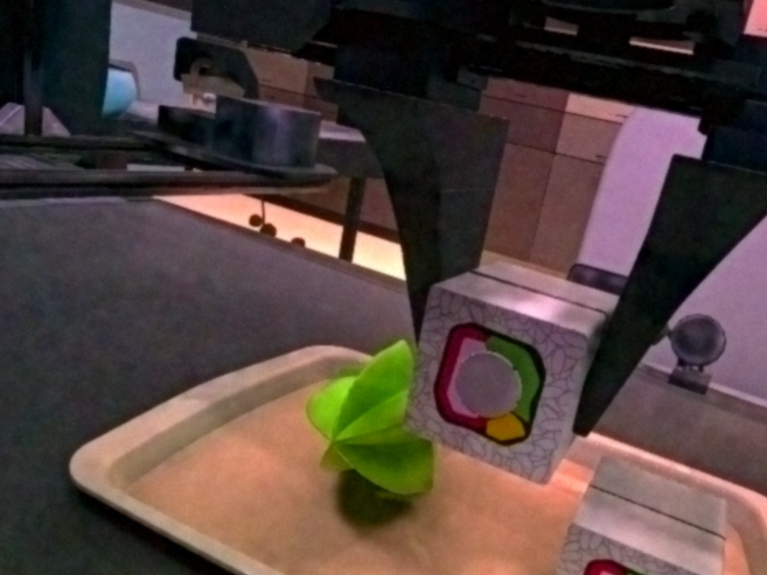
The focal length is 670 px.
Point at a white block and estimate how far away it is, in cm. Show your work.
Pixel: (513, 407)
Endpoints: (472, 457), (523, 289)
Size in the image = √((523 − 472)² + (457 − 289)²) = 176 px
True size ≈ 4.1 cm
Depth = focal length × true size ÷ size in the image = 670 × 4.1 ÷ 176 = 15.6 cm
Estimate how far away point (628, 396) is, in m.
0.371
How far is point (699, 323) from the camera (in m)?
0.414
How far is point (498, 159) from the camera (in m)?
0.186
